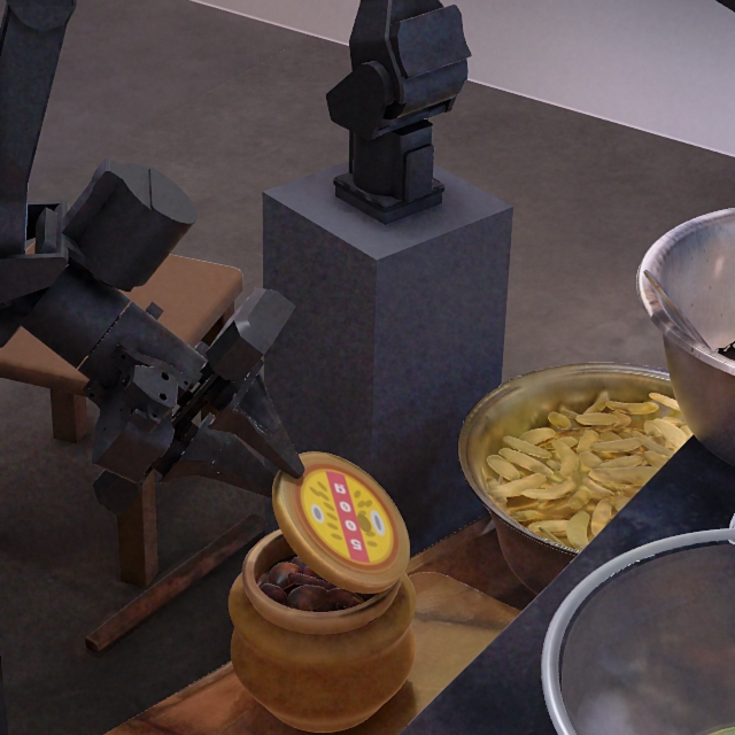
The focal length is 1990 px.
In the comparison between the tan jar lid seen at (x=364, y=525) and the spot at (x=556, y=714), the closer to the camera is the spot at (x=556, y=714).
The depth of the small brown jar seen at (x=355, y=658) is 1.30 m.
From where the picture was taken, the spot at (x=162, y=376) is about 1.23 m away.
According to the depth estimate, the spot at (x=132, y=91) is 2.85 m from the camera.
